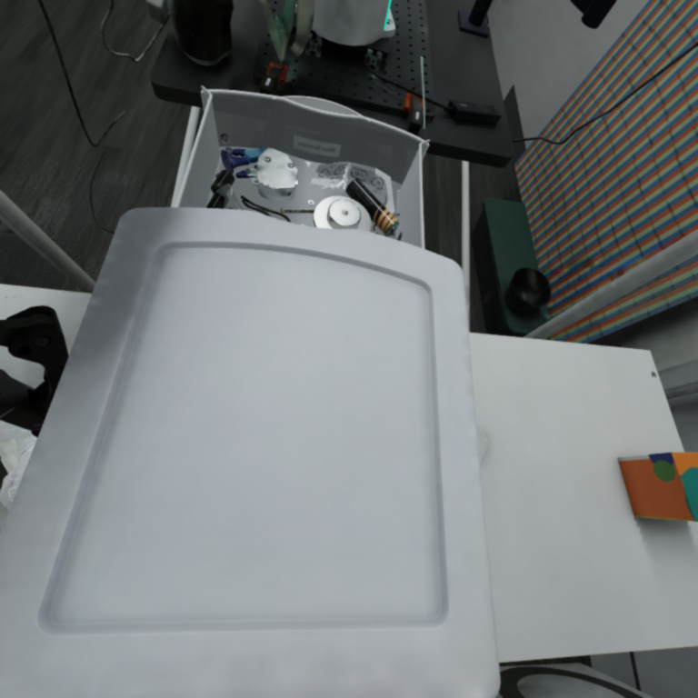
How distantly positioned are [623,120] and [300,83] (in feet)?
3.450

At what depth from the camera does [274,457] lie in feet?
0.471

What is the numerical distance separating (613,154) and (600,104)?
209 millimetres

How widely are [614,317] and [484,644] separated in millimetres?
1130

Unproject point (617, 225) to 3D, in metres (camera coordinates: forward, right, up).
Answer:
(1.015, 0.786, 0.360)

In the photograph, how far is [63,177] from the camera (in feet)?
4.106

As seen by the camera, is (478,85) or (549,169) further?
(549,169)

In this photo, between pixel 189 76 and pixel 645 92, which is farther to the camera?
pixel 645 92

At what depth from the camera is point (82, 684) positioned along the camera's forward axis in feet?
0.350

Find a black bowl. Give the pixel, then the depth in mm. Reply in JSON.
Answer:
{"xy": [536, 287], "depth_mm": 1198}

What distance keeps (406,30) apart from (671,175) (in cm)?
76.7

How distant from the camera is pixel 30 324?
185mm

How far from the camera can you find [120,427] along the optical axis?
0.137 m

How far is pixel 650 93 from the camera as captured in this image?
969 mm

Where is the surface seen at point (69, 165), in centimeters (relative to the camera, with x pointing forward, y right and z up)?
(127.4, -102.6, 67.3)

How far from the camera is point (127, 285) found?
0.511 feet

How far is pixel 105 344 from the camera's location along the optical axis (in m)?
0.145

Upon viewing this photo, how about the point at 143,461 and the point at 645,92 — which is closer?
the point at 143,461
